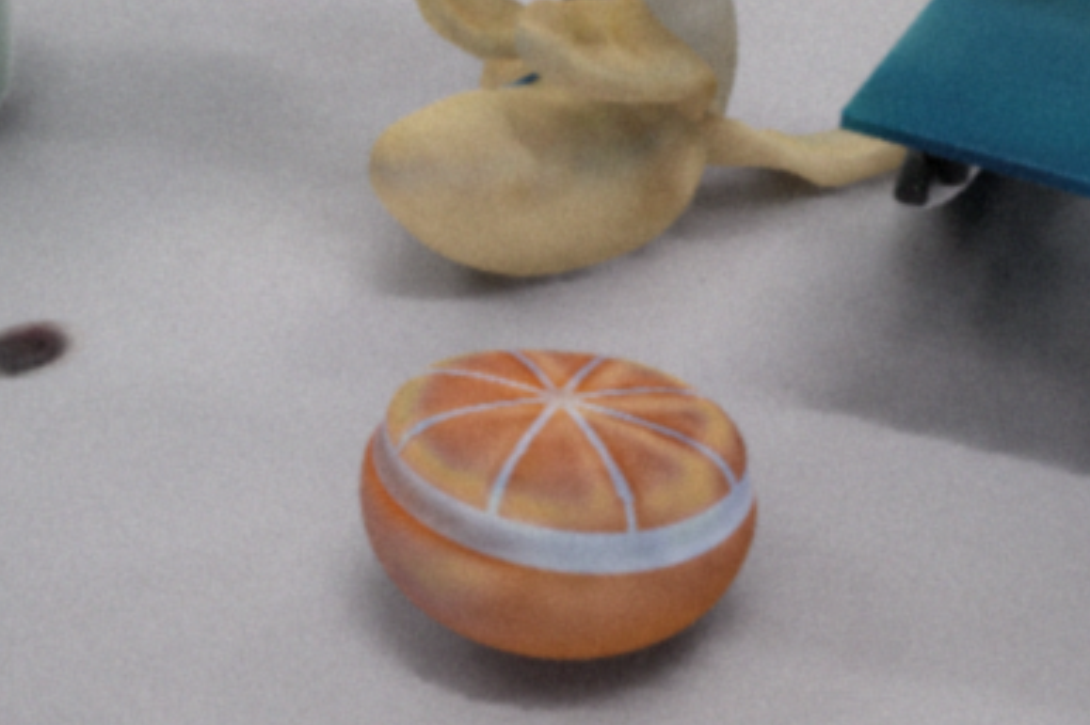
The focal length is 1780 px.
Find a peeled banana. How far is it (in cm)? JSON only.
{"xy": [552, 165], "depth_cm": 36.5}
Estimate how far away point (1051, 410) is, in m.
0.331
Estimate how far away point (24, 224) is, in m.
0.417
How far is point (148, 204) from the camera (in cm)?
42.4
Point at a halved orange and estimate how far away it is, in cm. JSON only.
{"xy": [520, 452], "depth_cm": 25.5}
